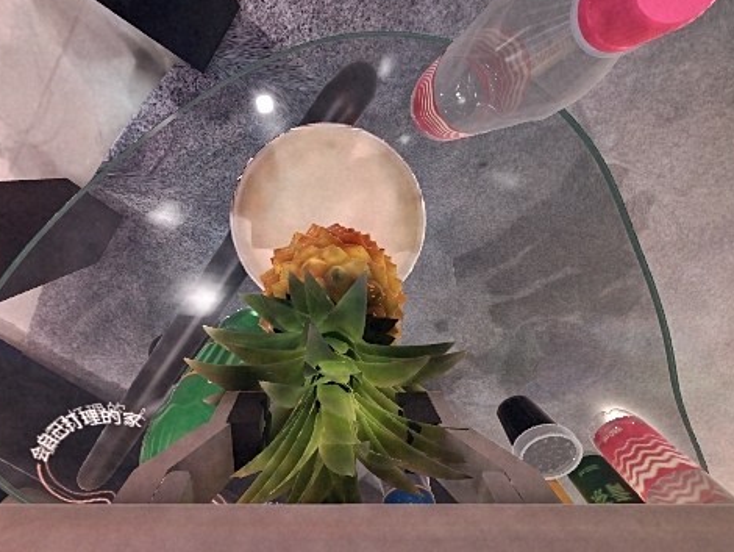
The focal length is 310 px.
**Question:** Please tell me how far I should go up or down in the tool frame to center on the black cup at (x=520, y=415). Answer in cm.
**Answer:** down 18.3 cm

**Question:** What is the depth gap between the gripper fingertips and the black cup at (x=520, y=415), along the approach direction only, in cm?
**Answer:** 22.2 cm

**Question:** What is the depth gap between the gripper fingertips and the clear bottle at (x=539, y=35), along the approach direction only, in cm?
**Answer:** 4.8 cm

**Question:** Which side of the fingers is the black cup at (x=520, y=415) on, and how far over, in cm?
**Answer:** right 22.8 cm

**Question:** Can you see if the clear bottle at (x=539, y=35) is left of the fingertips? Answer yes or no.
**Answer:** no

